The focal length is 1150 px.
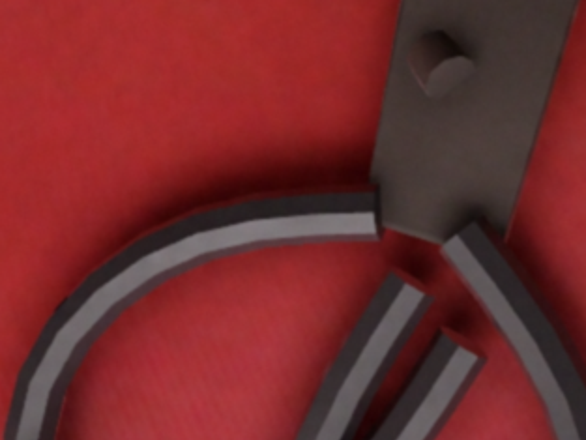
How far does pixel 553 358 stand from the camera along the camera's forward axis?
0.195 m

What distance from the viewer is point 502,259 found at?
0.198 m

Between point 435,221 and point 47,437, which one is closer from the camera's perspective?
point 435,221

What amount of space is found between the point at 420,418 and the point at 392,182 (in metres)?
0.042

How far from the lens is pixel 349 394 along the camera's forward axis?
0.678ft

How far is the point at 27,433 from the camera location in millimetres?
226

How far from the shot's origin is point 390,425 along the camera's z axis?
0.204m

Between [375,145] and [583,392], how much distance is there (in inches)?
2.26

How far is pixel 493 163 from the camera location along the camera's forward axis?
204 mm

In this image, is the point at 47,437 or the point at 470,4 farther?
the point at 47,437

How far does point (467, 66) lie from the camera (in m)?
0.203

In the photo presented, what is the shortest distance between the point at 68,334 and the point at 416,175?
7.3 centimetres

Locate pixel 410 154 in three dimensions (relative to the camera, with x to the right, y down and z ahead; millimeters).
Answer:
(21, -12, 208)

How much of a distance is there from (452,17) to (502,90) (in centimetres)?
1.6

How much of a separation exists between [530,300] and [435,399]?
2.4cm

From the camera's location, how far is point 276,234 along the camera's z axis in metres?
0.211

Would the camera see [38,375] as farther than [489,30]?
Yes

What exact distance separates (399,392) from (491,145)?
47 millimetres

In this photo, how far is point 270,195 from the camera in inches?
8.39

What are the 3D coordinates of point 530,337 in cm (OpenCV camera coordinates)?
(4.0, 2.0, 19.5)

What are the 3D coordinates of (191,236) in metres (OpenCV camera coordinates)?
(-0.019, 0.003, 0.215)
